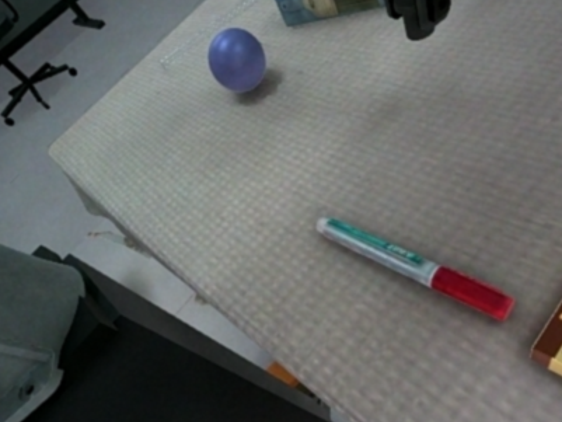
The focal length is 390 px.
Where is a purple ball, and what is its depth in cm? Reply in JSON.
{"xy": [233, 66], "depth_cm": 41.5}
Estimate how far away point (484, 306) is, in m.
0.222
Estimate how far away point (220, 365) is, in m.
0.482
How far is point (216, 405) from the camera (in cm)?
50.3
